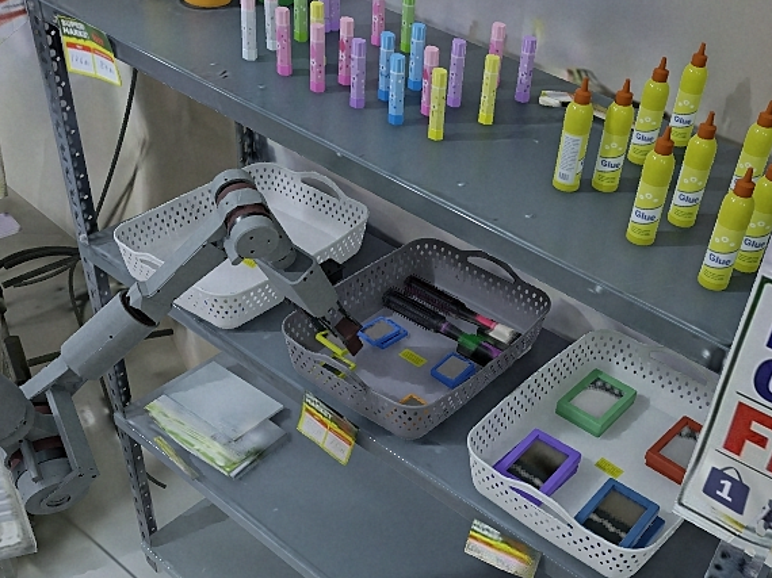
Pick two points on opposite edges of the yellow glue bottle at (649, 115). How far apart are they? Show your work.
Real span ≈ 11.6 cm
Edge pixels: (638, 163), (664, 56)
Apparent span = √((664 - 638)² + (163 - 56)²) = 110 px
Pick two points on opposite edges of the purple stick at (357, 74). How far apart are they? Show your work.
Real span ≈ 7.8 cm
Edge pixels: (357, 108), (358, 38)
Apparent span = √((358 - 357)² + (108 - 38)²) = 70 px
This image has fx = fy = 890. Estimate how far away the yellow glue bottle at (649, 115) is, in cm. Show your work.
Distance = focal length · real span / apparent span = 890 · 11.6 / 110 = 93.9 cm
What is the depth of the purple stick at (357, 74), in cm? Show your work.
Distance = focal length · real span / apparent span = 890 · 7.8 / 70 = 99.2 cm
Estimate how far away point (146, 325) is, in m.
0.944
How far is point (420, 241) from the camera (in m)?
1.387
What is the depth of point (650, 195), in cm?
81.4
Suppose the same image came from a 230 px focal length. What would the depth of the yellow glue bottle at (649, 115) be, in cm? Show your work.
Distance = focal length · real span / apparent span = 230 · 11.6 / 110 = 24.3 cm
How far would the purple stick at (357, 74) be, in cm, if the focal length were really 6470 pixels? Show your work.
Distance = focal length · real span / apparent span = 6470 · 7.8 / 70 = 720.9 cm
